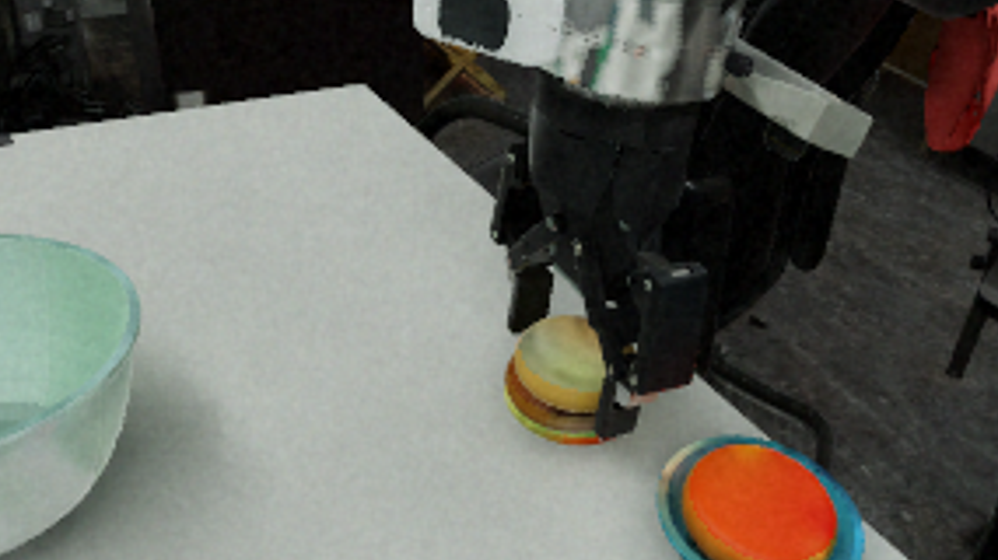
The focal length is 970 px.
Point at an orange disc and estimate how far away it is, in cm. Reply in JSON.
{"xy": [793, 523], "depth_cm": 43.6}
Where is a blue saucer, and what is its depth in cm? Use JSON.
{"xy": [681, 540], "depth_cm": 42.7}
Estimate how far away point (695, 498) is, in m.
0.440
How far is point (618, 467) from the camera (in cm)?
48.5
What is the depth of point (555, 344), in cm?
48.9
